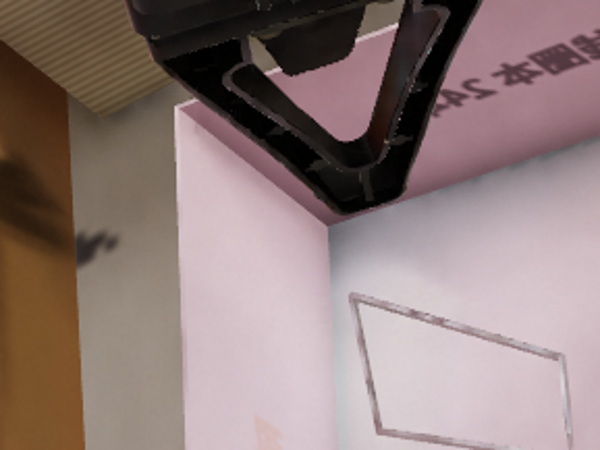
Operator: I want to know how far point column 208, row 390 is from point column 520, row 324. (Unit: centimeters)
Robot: 8.9 centimetres
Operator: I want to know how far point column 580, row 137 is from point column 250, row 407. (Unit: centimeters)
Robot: 12.0 centimetres
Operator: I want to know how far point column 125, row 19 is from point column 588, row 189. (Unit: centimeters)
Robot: 17.8 centimetres
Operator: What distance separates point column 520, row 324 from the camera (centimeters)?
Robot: 114.2 centimetres
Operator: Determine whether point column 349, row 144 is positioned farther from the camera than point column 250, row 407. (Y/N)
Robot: N
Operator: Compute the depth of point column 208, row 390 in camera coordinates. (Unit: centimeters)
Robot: 111.5 centimetres
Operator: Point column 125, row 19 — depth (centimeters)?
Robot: 126.1 centimetres
